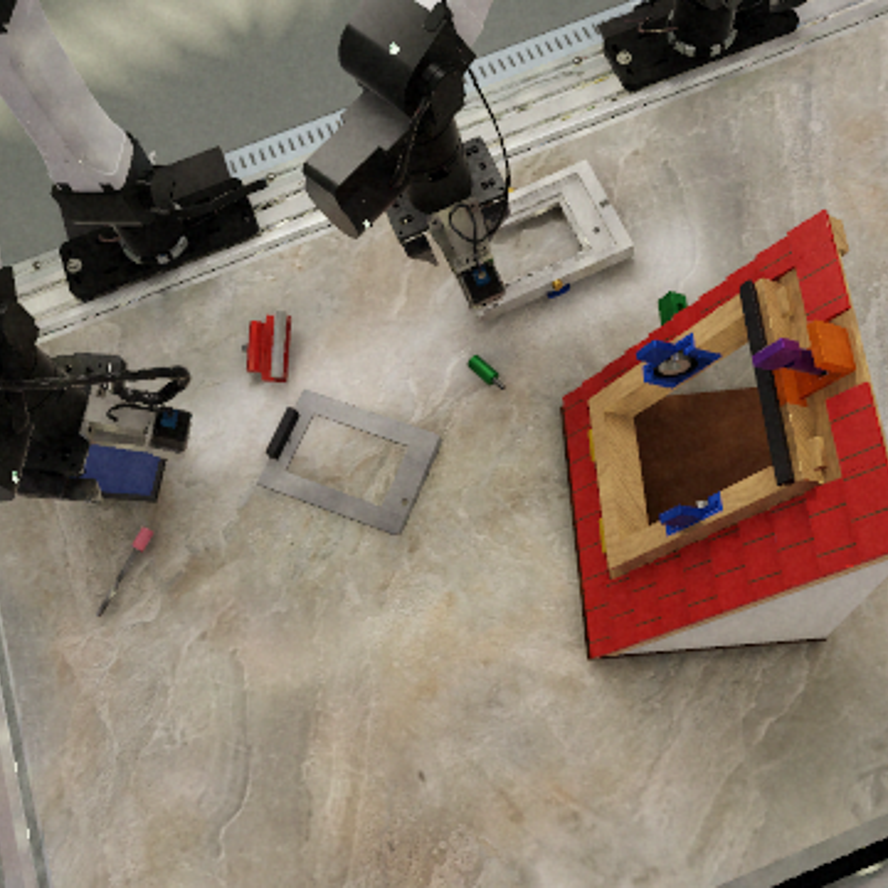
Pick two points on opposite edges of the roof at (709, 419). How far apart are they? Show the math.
True size ≈ 29.0 cm
Edge pixels: (678, 293), (766, 645)
Apparent size = √((766 - 678)² + (645 - 293)²) = 363 px
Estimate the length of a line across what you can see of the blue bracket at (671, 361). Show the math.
True size ≈ 5.1 cm
Edge pixels: (641, 361), (710, 361)
Apparent size = 710 - 641 = 69 px
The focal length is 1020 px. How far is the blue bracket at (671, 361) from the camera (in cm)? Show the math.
Depth = focal length · true size / apparent size = 1020 · 5.1 / 69 = 75.4 cm
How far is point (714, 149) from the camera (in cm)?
103.0
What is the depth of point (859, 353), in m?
0.637
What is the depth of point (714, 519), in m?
0.705
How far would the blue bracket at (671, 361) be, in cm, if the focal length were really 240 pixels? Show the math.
Depth = focal length · true size / apparent size = 240 · 5.1 / 69 = 17.7 cm
